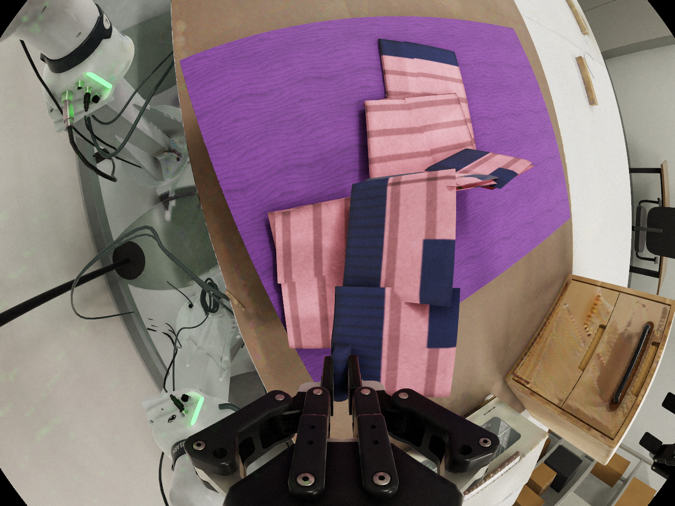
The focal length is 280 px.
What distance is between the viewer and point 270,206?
237 millimetres

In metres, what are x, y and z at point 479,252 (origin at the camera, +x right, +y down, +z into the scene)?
(0.178, -0.001, 0.314)

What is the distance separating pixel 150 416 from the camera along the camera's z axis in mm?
416

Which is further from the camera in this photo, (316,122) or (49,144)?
(49,144)

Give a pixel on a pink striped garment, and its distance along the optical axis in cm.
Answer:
(352, 250), 19.6 cm

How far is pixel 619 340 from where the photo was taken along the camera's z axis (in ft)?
1.105

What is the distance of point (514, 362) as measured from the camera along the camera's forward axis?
0.526m

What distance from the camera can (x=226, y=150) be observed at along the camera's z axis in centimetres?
21.8

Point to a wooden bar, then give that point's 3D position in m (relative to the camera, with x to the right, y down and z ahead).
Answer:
[591,97], at (0.834, -0.511, 0.521)

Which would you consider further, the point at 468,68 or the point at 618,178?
the point at 618,178

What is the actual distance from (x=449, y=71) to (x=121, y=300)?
1.275 meters

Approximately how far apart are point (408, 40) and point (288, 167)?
0.705 ft

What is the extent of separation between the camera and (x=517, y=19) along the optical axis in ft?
1.358

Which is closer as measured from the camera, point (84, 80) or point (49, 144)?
point (84, 80)

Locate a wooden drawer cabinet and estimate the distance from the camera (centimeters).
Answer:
[590, 396], 32.5 centimeters

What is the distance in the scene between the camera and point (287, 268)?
0.231m

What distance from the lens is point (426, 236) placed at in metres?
0.160

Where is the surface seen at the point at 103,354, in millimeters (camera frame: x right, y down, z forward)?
(-800, 348, 655)

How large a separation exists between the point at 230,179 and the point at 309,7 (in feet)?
1.040

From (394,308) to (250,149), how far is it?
0.178 m
